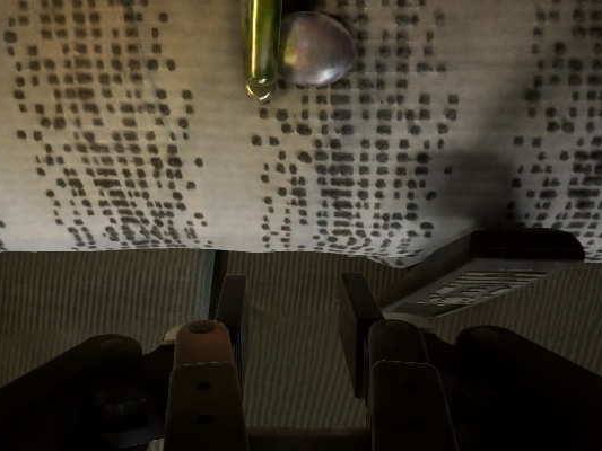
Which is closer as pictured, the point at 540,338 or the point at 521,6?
the point at 521,6

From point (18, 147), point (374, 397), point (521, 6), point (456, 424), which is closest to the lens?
point (374, 397)

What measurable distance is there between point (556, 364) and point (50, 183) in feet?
0.818

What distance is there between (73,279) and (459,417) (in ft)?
1.232

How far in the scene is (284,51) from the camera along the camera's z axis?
0.673 feet

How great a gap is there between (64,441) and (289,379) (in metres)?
0.371

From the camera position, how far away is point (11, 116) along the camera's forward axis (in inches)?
9.55

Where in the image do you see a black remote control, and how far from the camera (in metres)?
[537,254], 0.210 metres

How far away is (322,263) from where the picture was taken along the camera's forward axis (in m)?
0.446

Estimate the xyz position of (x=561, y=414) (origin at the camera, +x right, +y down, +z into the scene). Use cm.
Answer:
(4.6, 3.3, 8.9)

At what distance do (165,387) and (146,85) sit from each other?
6.51 inches

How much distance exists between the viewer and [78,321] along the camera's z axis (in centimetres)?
41.3

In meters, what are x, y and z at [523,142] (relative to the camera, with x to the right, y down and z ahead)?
(0.102, -0.038, 0.232)

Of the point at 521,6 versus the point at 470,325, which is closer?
the point at 521,6

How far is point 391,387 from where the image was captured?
8.2 cm

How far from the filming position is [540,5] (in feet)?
0.714

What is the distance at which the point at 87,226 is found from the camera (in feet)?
0.915

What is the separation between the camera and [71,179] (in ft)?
0.846
